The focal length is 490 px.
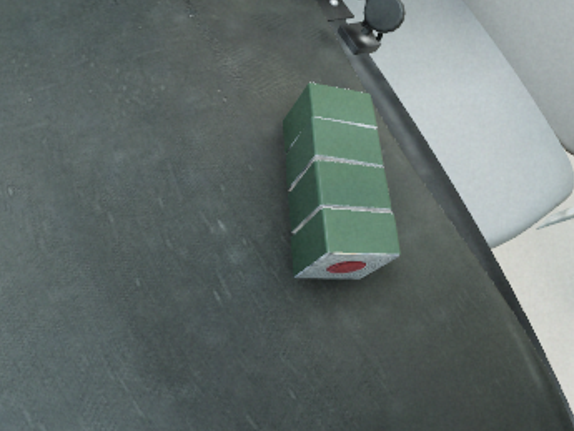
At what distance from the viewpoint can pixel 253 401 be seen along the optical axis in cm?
20.2

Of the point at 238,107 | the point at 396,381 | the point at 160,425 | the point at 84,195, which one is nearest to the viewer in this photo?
the point at 160,425

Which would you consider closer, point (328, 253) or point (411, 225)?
point (328, 253)

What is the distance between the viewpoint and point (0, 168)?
0.198 metres

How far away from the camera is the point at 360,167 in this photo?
222 mm

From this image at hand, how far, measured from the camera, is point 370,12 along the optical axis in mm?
301

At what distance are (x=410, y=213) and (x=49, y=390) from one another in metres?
0.205

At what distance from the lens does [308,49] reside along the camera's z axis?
0.296 m

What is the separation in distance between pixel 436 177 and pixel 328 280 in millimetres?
106

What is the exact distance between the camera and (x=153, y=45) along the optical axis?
255 millimetres

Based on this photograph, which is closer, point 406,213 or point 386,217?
point 386,217

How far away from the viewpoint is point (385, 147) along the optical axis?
285 millimetres

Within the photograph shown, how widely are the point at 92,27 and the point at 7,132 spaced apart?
8.1 cm

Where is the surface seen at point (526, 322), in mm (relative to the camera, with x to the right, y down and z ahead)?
(149, 67, 277)

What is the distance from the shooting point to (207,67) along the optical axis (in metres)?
0.262

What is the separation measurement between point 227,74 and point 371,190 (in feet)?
0.356

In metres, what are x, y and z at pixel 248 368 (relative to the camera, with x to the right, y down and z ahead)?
(-0.016, 0.067, 0.207)
